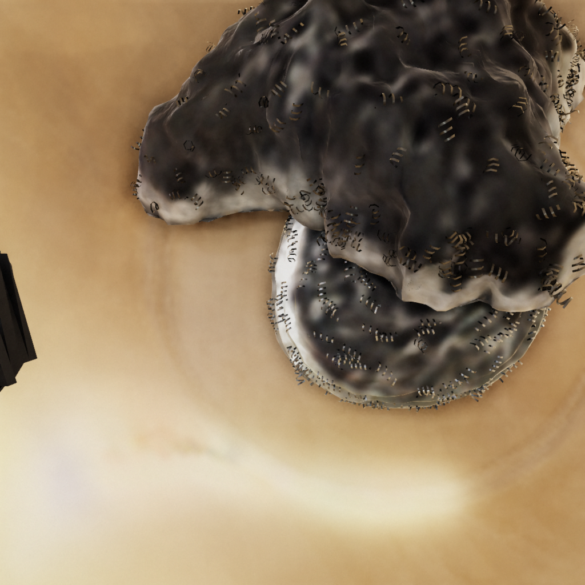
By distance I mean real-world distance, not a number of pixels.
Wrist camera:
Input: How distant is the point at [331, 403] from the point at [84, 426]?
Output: 7.9 cm.
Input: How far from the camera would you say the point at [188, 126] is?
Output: 15.0 cm.
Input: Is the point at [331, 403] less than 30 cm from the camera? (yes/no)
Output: Yes.
